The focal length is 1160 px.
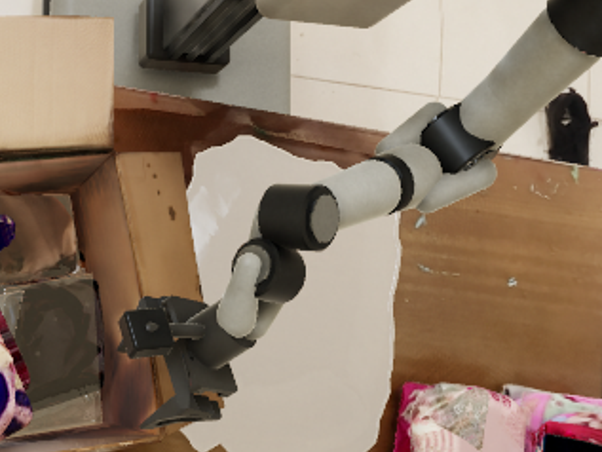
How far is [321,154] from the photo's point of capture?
68.95 inches

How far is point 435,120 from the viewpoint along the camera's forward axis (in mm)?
1291

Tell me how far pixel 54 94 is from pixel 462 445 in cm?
82.8

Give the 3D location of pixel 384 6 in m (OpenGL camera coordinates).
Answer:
(0.102, 0.268, -1.426)

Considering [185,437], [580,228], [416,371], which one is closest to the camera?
[185,437]

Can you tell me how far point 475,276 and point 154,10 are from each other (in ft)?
2.559

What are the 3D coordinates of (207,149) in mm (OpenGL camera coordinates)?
(-135, 112, -1691)

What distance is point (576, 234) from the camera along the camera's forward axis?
1.888m

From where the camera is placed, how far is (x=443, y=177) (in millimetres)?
1286

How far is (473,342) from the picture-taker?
1.804 m

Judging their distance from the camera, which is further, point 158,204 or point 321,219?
point 158,204

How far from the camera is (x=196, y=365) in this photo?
1.125 m

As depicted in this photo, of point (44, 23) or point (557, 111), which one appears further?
point (557, 111)

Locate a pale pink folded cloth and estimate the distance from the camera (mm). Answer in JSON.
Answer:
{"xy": [445, 428], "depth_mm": 1685}

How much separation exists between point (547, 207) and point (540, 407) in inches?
13.03

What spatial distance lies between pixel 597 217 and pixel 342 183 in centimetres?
87.0

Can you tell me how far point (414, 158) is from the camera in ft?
4.120

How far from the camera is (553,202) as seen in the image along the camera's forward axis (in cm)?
188.0

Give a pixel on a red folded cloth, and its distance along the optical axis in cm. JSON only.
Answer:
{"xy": [574, 430], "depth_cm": 168.2}
